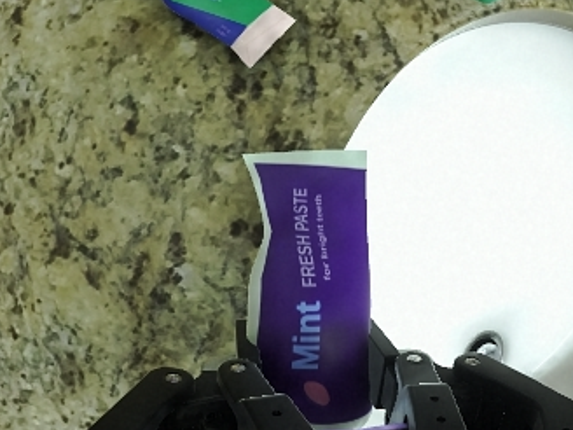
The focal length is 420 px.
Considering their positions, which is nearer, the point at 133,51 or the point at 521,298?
the point at 133,51

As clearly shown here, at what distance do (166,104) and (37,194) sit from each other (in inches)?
3.29

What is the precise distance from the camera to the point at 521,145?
0.373 m

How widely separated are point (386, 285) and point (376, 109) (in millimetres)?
158

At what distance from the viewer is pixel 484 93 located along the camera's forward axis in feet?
1.115

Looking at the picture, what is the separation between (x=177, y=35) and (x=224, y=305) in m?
0.141

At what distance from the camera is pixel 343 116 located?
21.1 centimetres

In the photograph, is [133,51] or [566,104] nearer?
[133,51]

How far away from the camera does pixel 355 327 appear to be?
0.140m

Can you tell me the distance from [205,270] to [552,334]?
41.9cm

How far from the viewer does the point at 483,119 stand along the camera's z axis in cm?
35.6

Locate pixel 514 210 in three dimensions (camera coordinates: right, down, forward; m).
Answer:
(0.238, -0.004, 0.392)

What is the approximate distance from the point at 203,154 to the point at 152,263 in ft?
0.196

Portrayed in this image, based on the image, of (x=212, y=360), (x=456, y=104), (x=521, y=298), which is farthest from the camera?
(x=521, y=298)

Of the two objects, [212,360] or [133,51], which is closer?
[212,360]

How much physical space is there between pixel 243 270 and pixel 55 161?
0.113 meters

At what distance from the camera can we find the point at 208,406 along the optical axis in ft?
0.347

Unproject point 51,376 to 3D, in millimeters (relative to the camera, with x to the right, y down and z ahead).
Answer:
(-128, 91, 193)

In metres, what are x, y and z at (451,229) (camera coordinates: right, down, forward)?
(0.160, 0.014, 0.384)

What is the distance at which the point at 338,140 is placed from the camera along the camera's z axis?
0.211 m

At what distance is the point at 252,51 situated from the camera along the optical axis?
0.639ft

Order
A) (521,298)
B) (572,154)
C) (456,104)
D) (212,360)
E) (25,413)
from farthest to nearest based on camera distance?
(521,298) → (572,154) → (456,104) → (25,413) → (212,360)

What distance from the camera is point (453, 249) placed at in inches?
15.26
